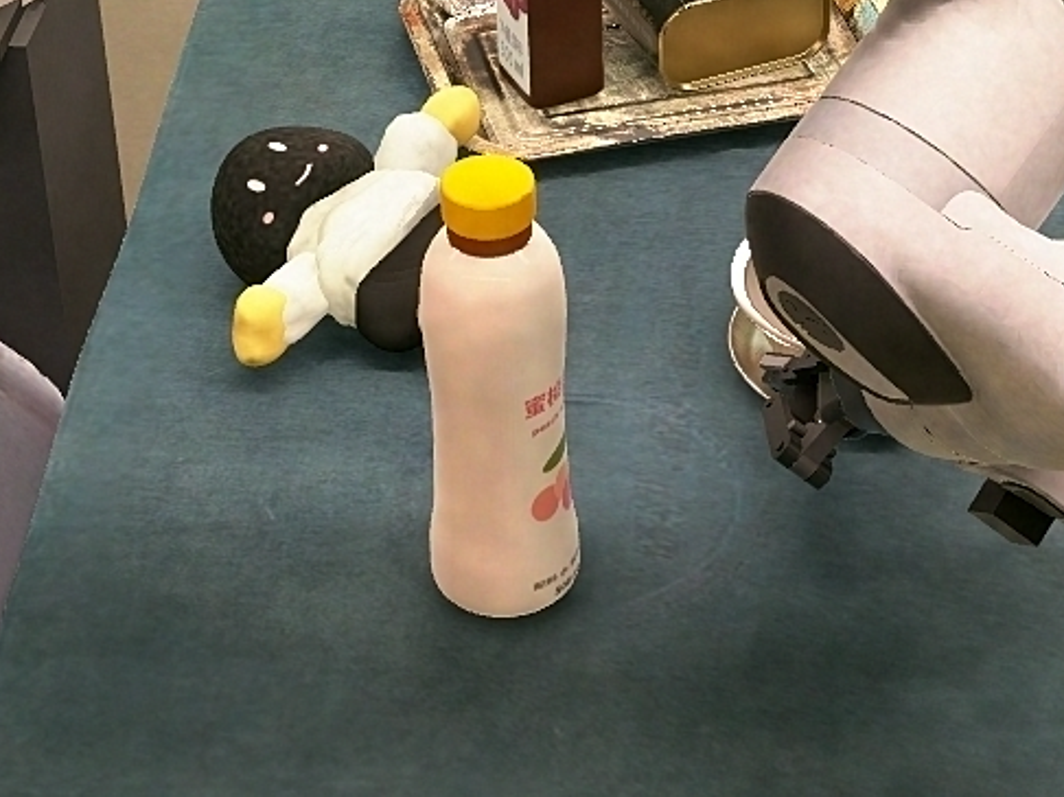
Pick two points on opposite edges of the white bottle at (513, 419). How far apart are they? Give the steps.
Actual size ≈ 5.4 cm
Endpoints: (433, 423), (564, 417)
Size in the image = √((564 − 433)² + (423 − 417)²) = 131 px
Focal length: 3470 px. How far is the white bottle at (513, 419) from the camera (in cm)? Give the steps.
Distance = focal length × actual size ÷ size in the image = 3470 × 5.4 ÷ 131 = 143.0 cm
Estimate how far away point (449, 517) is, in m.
1.469
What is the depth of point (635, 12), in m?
1.822
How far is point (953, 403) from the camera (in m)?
1.286
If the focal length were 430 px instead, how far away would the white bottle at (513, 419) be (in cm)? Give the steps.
Distance = focal length × actual size ÷ size in the image = 430 × 5.4 ÷ 131 = 17.7 cm
